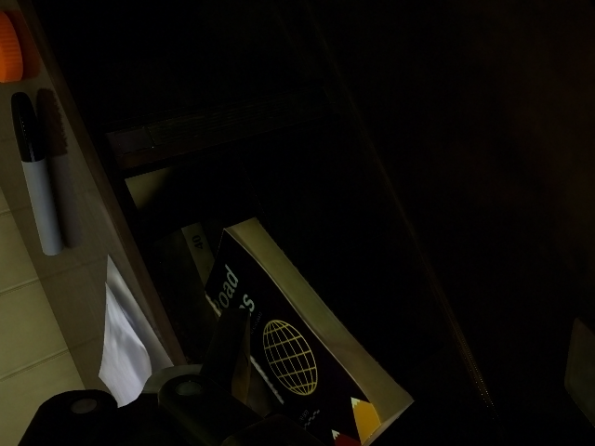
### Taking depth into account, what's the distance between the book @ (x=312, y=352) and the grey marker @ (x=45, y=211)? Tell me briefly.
It comes to 25.0cm.

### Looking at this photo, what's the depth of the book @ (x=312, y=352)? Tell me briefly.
Its depth is about 42.9cm.

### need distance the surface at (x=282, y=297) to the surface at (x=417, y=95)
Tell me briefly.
Estimated: 20.5cm.

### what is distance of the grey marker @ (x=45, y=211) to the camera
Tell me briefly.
Looks like 48.5cm.

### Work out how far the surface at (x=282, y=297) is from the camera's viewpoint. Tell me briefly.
Roughly 44.1cm from the viewpoint.

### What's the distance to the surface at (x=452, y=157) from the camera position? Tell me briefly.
It's about 48.4cm away.

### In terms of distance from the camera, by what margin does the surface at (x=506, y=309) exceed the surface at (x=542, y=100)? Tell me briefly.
Looks like 7.7cm.

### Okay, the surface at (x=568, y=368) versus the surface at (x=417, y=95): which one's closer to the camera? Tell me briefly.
The closer one is the surface at (x=568, y=368).

